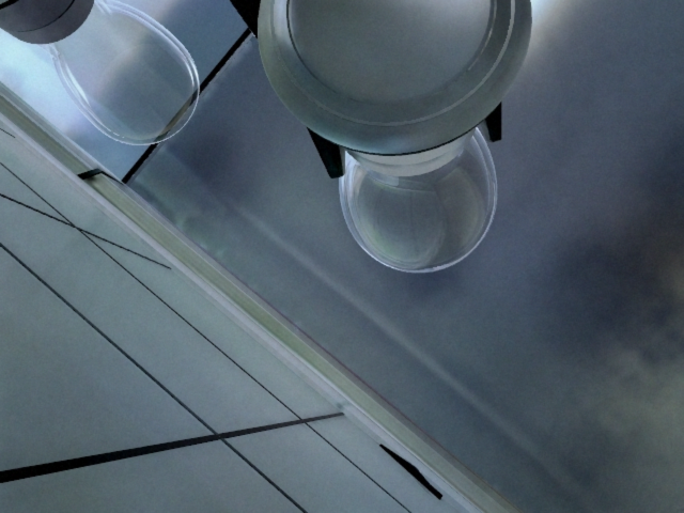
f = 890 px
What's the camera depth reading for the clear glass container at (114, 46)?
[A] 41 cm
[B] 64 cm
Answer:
[A]
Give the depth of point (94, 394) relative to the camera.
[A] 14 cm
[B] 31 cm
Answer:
[A]
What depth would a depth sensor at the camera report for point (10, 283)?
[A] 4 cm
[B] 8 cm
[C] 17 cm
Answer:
[C]
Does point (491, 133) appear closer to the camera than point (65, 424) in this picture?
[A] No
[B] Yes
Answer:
[A]
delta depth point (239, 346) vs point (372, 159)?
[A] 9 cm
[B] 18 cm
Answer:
[A]
